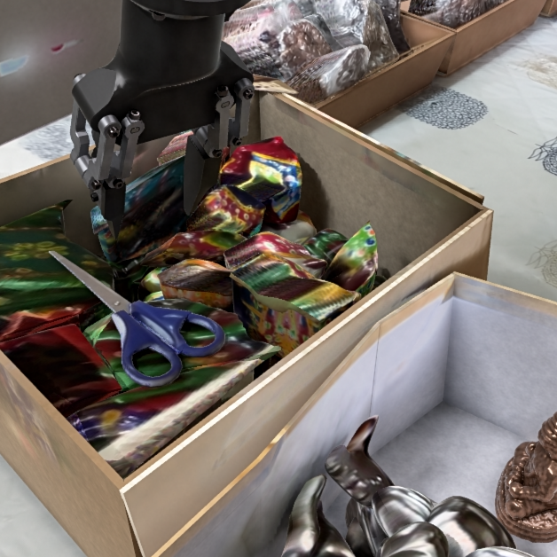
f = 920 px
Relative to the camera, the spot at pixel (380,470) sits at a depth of fifty-six centimetres.
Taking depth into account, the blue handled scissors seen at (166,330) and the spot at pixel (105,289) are six centimetres apart.
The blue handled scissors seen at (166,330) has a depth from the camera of fifty-nine centimetres.
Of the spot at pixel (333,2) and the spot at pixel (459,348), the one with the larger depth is the spot at pixel (333,2).
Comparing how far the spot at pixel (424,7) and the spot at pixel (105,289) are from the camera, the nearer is the spot at pixel (105,289).
